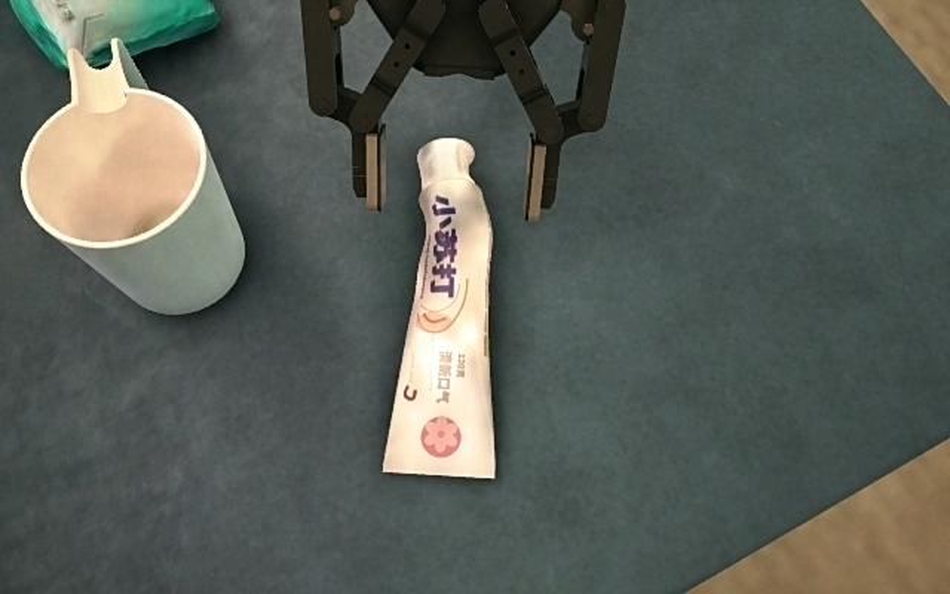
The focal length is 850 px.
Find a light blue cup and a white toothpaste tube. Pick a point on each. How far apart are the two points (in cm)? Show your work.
Light blue cup: at (104, 174), depth ≈ 42.3 cm
White toothpaste tube: at (457, 441), depth ≈ 42.5 cm
Offset across the image ≈ 21.9 cm
Depth offset = 42.5 − 42.3 = 0.2 cm
Total distance = √(offset across the image² + depth offset²) = √(21.9² + 0.2²) = 21.9 cm
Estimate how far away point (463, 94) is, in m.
0.51
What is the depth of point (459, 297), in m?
0.43
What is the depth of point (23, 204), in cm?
47.7
